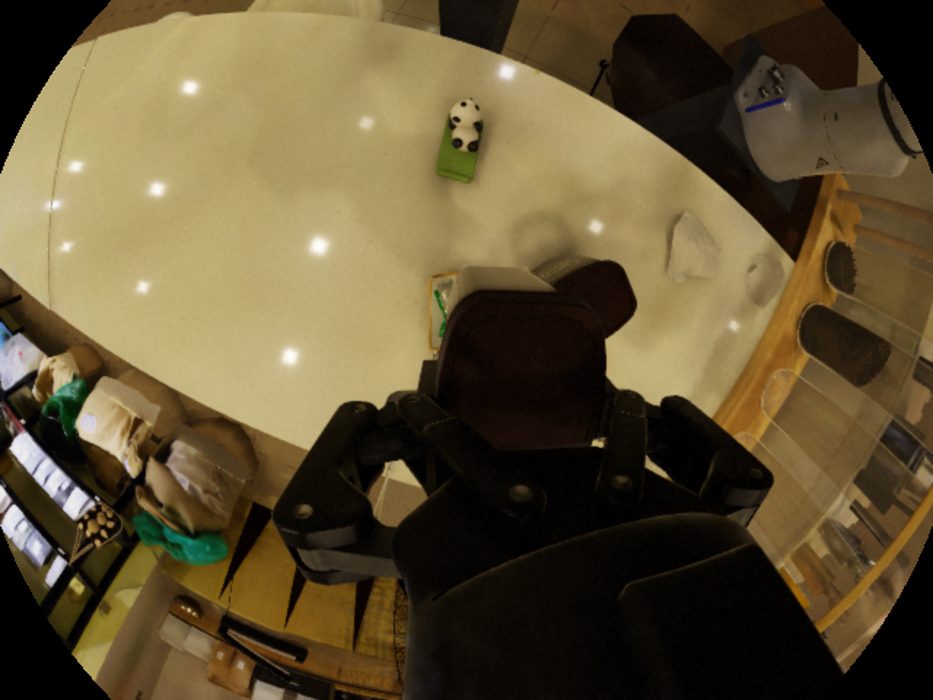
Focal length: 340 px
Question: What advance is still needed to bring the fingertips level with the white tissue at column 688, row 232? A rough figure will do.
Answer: 22 cm

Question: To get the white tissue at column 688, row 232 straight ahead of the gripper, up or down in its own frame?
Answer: Up

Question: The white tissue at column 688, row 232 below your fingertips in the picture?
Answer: No

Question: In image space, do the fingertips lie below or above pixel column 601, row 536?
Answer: Above

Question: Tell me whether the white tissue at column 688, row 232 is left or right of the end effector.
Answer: Right

